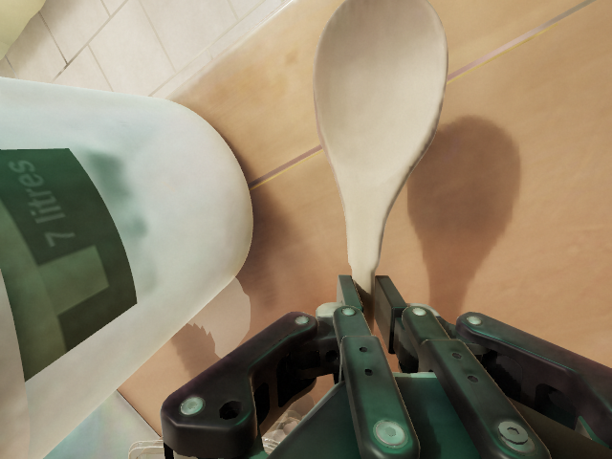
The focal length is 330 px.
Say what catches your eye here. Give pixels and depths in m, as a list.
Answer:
- wooden spoon (403,98): 0.136 m

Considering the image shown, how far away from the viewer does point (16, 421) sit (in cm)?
8.6

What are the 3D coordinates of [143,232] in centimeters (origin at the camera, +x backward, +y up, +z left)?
(-13.3, -0.1, 6.6)

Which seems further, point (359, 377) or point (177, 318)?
point (177, 318)

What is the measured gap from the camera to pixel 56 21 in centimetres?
132.9

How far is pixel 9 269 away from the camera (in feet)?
0.285

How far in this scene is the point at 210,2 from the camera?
1.089 meters

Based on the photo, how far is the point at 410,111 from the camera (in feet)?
0.445

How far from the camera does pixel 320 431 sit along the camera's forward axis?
74 millimetres

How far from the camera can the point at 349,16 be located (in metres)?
0.131

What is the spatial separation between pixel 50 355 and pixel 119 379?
1.99 inches

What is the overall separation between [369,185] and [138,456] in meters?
0.288

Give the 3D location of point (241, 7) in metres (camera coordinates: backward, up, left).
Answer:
(-1.059, 0.722, 0.210)

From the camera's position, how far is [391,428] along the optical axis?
6.7 cm

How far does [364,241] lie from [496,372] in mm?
71

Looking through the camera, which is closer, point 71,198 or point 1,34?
point 71,198

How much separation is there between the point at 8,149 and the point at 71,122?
33mm

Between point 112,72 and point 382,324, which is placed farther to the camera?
point 112,72
